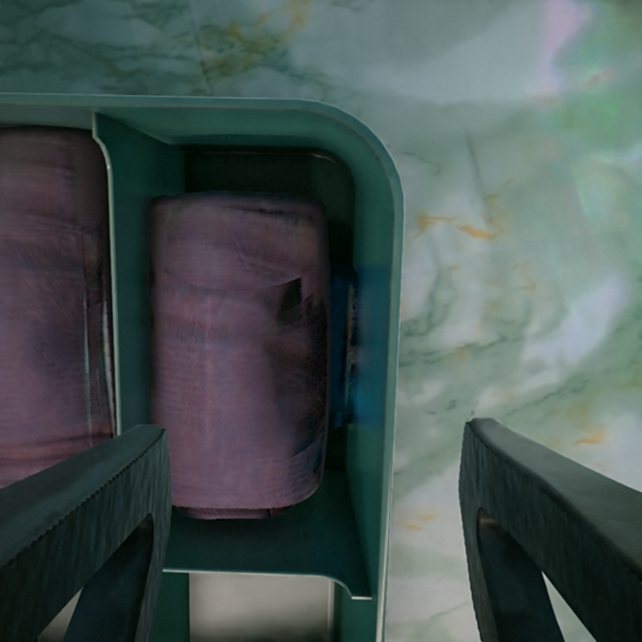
proximity winner the point at 583,83 vs the purple rolled sock at 210,400 = the purple rolled sock at 210,400
camera-nearest of the point at 173,275 and the point at 190,189 = the point at 173,275
deeper object, the point at 594,23 vs the point at 537,578 = the point at 594,23
direct distance the point at 537,578–the purple rolled sock at 210,400 = 108 millimetres
distance from camera to the point at 625,435 = 245 millimetres
the point at 301,159 distance from viewpoint = 230 millimetres
dist the point at 625,435 to the point at 173,275 = 160 millimetres
